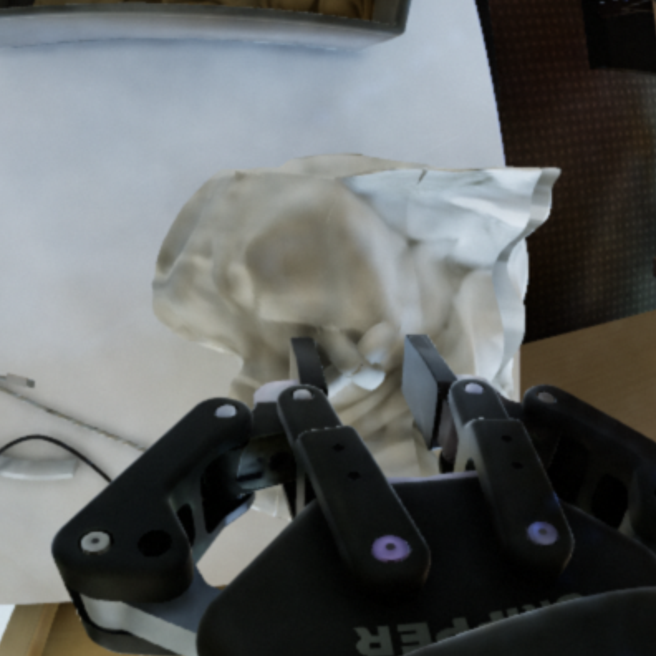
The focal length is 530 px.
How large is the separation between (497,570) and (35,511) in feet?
1.763

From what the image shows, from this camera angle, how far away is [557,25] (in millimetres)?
1090

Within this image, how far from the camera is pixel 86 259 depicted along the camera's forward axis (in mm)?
386

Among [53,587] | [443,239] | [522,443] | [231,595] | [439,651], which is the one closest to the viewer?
[439,651]

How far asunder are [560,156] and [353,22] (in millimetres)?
1176

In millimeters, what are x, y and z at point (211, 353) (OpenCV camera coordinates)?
(-98, 21, 431)

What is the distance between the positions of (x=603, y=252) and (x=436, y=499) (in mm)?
1468

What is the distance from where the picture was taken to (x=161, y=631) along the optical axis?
7.2 cm

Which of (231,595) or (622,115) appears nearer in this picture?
(231,595)

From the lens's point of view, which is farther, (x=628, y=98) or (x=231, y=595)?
(x=628, y=98)

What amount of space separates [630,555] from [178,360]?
0.396 metres

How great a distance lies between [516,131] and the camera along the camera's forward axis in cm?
118.0

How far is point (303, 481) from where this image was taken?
0.101m

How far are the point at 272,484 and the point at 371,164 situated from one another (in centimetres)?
11.3

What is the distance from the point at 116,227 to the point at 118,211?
0.013m

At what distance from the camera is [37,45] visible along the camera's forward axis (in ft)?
1.043

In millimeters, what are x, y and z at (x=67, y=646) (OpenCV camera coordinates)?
(-335, 424, 542)

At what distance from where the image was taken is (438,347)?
19.6cm

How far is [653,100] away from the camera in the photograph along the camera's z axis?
46.64 inches

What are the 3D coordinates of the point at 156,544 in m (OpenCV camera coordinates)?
(-0.028, 0.036, 0.079)

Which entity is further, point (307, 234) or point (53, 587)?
point (53, 587)

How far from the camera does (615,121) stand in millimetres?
1197

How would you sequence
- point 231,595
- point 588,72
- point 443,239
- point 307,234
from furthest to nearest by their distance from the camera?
point 588,72 → point 443,239 → point 307,234 → point 231,595
